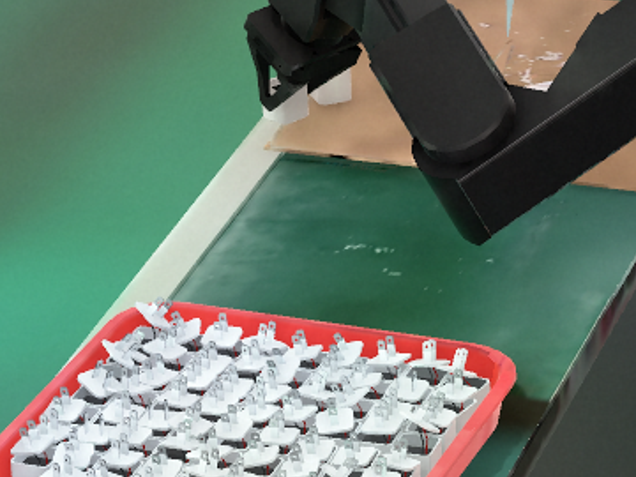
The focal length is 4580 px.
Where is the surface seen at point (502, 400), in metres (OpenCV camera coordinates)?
(0.141, 0.124, 3.505)

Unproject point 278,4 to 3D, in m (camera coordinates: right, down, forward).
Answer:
(-0.034, -0.198, 3.876)

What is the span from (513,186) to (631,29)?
155 millimetres

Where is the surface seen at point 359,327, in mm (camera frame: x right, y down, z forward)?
(33, 70, 3614)

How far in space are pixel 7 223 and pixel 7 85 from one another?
0.939ft

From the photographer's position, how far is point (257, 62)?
12.928ft

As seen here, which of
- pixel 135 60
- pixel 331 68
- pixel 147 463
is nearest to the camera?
pixel 147 463

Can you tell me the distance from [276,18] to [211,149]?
18.3 cm

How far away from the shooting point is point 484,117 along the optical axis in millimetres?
3565

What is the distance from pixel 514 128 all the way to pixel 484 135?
0.031 meters

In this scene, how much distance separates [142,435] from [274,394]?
0.385ft

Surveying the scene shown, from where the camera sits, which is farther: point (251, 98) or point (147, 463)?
point (251, 98)

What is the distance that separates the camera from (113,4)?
4336 mm

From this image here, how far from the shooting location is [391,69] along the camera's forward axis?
11.976 feet

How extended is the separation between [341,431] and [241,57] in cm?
80.4

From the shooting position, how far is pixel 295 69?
3896 millimetres

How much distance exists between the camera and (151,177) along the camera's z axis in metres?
3.993

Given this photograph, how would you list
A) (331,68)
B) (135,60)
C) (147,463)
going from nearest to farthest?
(147,463) < (331,68) < (135,60)

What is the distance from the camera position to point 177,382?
3523 mm

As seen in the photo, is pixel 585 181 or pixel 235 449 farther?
pixel 585 181

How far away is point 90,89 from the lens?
4.165m

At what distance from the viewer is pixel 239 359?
11.816ft

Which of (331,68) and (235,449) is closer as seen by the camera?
(235,449)
